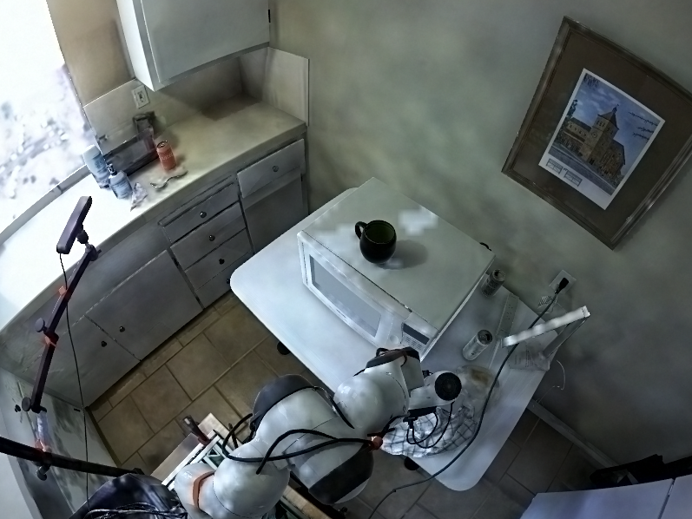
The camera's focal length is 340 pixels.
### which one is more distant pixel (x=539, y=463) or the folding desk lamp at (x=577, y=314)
Pixel (x=539, y=463)

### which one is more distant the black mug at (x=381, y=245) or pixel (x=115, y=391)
Pixel (x=115, y=391)

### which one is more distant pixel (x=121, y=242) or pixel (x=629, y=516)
Pixel (x=121, y=242)

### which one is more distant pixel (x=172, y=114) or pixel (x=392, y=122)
Pixel (x=172, y=114)

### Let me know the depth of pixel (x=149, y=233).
1.35 m

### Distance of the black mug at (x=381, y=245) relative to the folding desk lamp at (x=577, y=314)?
0.64 m

